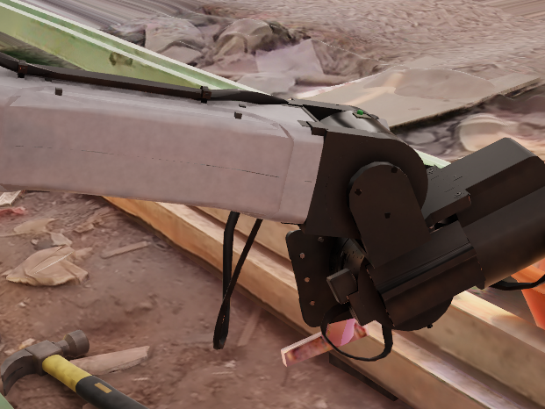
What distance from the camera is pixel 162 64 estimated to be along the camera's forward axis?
1824 mm

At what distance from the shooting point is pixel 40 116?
54.1 cm

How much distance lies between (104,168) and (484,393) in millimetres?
471

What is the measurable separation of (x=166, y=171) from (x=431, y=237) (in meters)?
0.16

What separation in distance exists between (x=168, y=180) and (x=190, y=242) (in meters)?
0.71

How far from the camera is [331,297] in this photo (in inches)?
29.13

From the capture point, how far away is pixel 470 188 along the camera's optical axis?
63.0 cm

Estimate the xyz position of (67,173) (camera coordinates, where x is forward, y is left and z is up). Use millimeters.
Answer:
(557, 102, 15)

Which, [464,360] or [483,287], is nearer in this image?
[483,287]

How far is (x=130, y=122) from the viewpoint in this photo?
558 millimetres

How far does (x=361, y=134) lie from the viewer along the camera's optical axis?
1.923ft

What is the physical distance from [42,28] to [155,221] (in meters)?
0.90

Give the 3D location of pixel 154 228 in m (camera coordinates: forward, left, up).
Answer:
(1.354, 0.142, -0.029)

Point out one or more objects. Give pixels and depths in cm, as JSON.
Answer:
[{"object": "pale wood chip", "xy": [110, 359], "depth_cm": 117.1}, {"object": "crumpled brown leaf", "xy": [51, 259], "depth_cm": 134.3}]

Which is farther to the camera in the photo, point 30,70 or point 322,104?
point 322,104

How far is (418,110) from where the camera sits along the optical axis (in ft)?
5.53

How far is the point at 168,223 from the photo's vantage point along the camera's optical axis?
1322 millimetres

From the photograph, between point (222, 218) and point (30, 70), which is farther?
point (222, 218)
